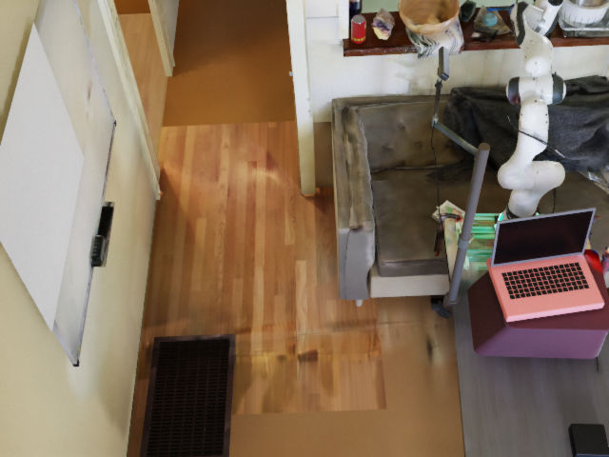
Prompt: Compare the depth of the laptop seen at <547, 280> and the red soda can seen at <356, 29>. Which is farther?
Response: red soda can

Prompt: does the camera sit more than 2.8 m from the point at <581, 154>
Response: yes

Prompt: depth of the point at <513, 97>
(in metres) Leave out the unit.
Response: 3.09

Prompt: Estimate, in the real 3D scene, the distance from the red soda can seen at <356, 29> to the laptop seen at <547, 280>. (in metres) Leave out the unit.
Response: 1.43

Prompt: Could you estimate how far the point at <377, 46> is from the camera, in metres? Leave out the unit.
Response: 3.70

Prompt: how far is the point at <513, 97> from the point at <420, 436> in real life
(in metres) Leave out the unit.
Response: 1.59

